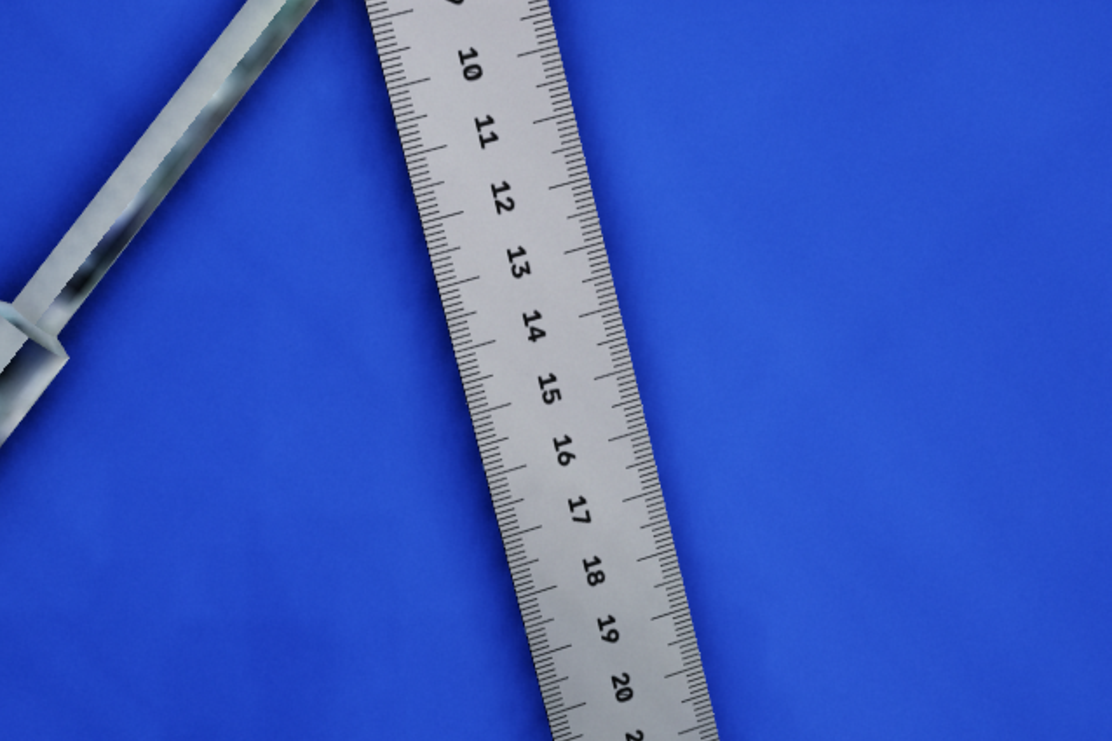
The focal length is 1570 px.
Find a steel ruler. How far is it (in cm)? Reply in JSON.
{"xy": [605, 611], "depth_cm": 24.8}
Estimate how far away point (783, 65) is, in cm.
24.5
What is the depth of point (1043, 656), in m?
0.263
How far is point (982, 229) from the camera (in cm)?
25.2
